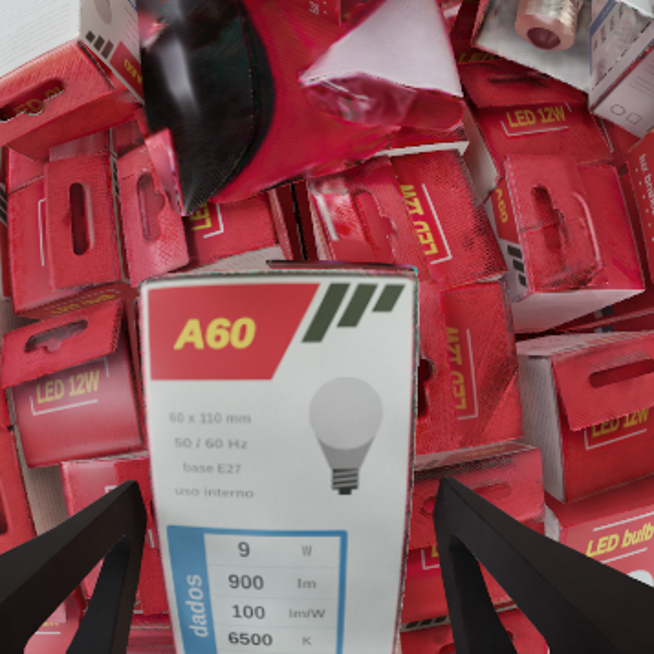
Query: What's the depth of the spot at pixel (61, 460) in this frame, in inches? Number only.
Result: 6.1
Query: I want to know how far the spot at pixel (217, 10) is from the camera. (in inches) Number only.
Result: 6.5
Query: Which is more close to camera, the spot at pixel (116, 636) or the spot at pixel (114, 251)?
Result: spot at pixel (116, 636)
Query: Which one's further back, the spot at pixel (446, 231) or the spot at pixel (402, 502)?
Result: spot at pixel (446, 231)
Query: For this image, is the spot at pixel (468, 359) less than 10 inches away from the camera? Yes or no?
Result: yes
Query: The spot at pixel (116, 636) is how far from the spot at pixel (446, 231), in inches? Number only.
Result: 6.3
